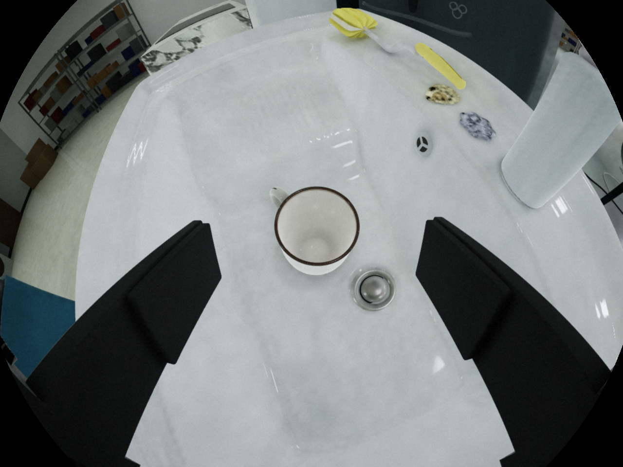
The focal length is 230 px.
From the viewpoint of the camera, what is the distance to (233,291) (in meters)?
0.265

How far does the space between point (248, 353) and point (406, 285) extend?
0.678ft

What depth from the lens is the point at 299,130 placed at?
309 mm

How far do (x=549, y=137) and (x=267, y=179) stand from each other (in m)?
0.316

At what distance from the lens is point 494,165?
14.5cm

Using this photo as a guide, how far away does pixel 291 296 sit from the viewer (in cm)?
27.3

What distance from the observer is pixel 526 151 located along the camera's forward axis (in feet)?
0.340

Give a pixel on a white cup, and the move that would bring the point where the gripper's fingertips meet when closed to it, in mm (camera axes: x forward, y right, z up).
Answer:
(303,231), offset (212, -12, 9)

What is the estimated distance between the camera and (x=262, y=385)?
0.214 m

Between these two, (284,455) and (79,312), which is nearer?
(79,312)

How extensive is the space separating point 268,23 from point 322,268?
0.677 metres

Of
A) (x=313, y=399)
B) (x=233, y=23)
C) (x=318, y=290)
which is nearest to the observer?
(x=313, y=399)

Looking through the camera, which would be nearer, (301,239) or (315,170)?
(301,239)

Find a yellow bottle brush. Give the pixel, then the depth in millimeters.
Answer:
(345, 16), 232 millimeters

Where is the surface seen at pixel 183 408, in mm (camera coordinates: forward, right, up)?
(121, -100, -137)

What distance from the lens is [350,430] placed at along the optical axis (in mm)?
186

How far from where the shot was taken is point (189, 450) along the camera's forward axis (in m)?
0.096

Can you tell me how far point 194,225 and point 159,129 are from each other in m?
0.298

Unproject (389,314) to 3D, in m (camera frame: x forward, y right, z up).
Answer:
(0.254, 0.095, -0.098)
